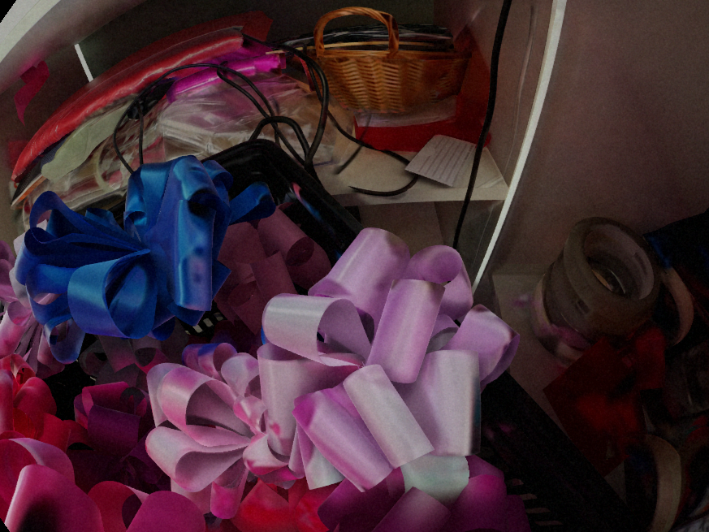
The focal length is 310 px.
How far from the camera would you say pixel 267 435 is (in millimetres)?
105

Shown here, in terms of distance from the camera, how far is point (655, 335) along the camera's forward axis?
0.626ft

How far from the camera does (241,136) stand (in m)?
0.311

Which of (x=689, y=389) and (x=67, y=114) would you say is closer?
(x=689, y=389)

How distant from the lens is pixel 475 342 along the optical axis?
105 mm

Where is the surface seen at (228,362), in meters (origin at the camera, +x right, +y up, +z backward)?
(-0.060, -0.046, -0.133)

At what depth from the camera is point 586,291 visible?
0.619 feet

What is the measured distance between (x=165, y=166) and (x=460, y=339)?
174 mm

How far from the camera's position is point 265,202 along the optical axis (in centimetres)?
15.8

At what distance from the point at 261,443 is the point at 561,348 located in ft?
0.844

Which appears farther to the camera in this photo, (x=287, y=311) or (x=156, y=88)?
(x=156, y=88)

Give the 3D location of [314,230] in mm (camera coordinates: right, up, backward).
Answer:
(-27, 24, -209)

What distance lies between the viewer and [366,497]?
107mm

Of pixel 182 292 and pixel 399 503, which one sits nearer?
pixel 399 503

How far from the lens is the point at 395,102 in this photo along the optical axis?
1.088 feet

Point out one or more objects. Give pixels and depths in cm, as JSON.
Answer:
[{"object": "lilac bow", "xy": [315, 398], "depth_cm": 8.6}, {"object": "blue bow", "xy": [110, 268], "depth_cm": 9.6}, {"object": "red glossy package", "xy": [95, 98], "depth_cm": 26.9}]

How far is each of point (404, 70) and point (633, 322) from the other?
0.327 meters

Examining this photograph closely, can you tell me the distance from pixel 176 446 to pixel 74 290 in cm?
7.6
